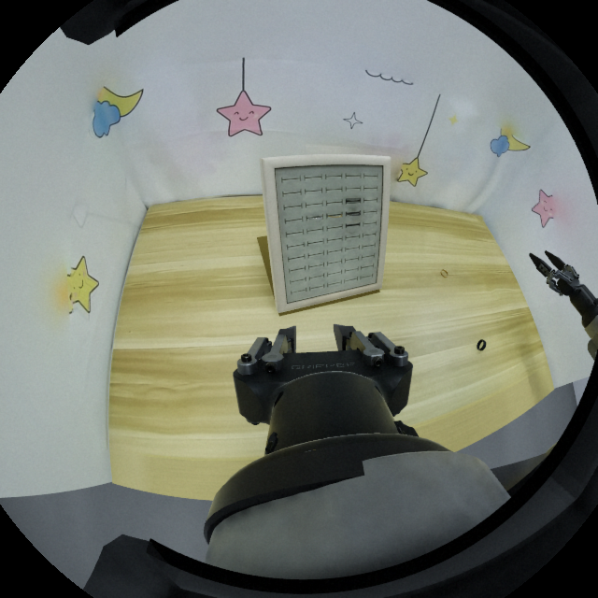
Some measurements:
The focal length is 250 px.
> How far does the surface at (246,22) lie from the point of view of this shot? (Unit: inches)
8.5 inches.
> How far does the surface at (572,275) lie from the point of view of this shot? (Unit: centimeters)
28.8 centimeters.
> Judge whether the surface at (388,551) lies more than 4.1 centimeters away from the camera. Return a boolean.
False
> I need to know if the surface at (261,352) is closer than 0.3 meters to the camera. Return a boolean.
True
